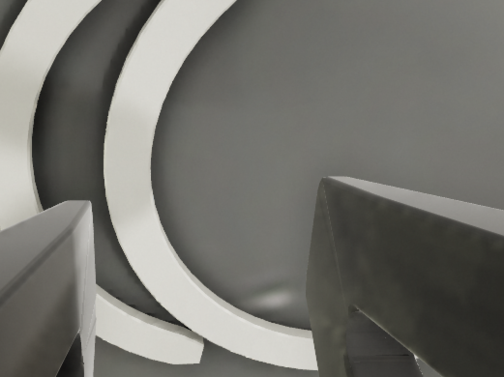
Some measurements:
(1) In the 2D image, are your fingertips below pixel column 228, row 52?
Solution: yes
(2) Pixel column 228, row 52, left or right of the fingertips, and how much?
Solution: right by 0.5 centimetres
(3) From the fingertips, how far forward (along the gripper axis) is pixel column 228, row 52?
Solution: approximately 2.6 centimetres
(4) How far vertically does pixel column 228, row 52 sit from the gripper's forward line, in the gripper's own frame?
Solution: up by 1.3 centimetres
